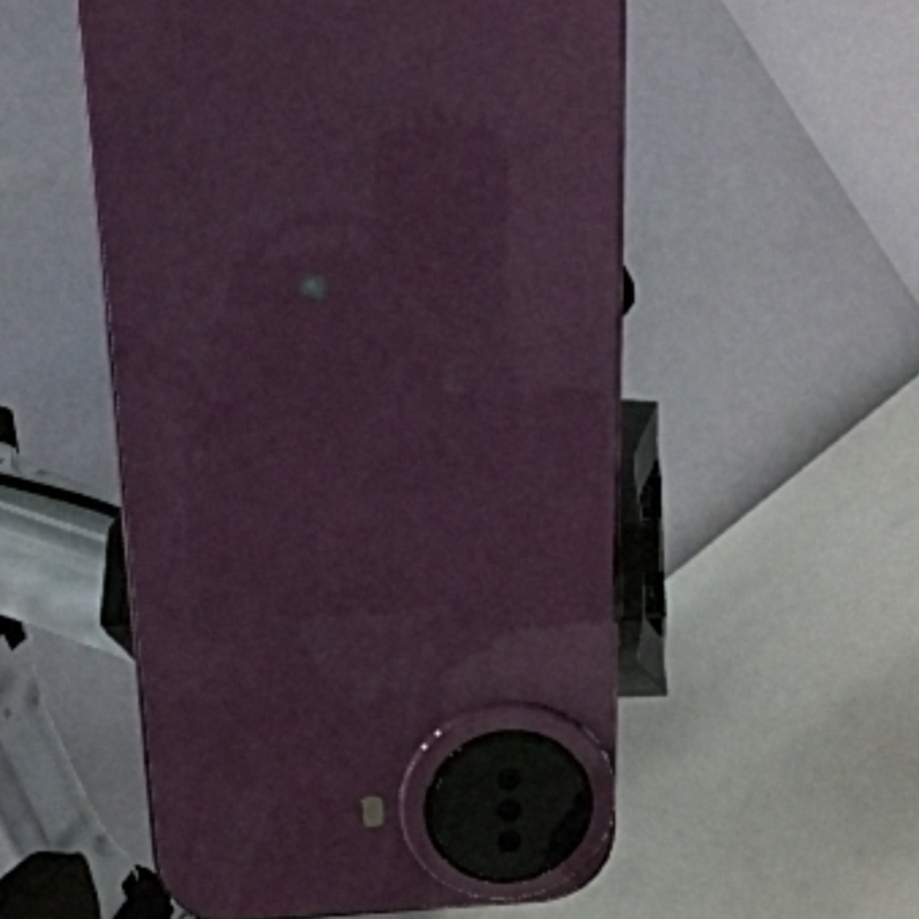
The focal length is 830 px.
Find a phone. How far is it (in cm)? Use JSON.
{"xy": [367, 538], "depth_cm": 11.9}
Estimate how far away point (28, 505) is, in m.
0.35
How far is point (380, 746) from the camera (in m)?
0.12
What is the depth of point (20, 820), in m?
0.43
